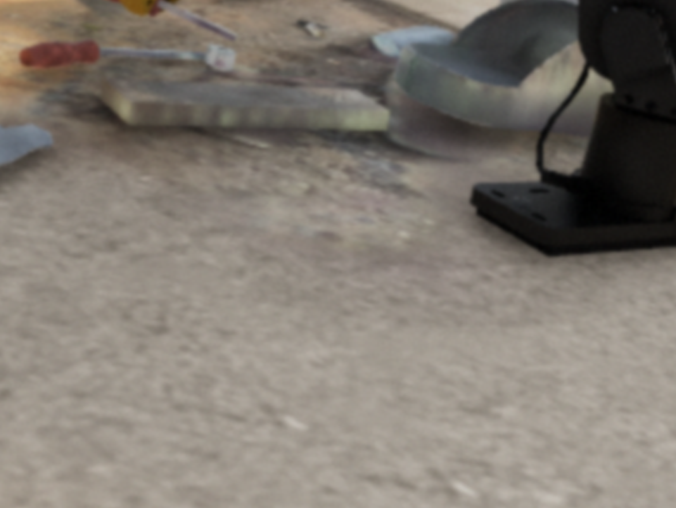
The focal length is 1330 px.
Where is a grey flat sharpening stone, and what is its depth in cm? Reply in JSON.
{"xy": [167, 96], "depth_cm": 82.2}
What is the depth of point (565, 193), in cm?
78.9
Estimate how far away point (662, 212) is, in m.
0.771
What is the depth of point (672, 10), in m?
0.736
